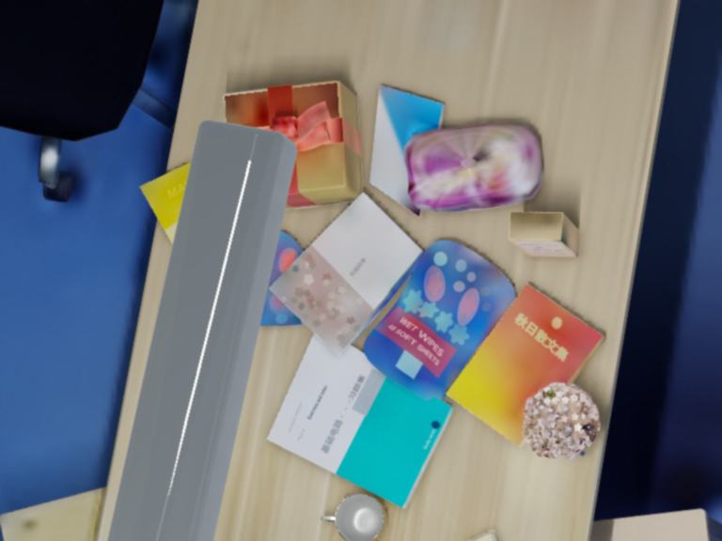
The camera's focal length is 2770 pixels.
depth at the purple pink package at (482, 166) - 4.5 m.
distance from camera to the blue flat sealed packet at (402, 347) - 4.5 m.
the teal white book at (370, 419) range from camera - 4.5 m.
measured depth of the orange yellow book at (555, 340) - 4.4 m.
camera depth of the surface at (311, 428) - 4.5 m.
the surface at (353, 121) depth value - 4.5 m.
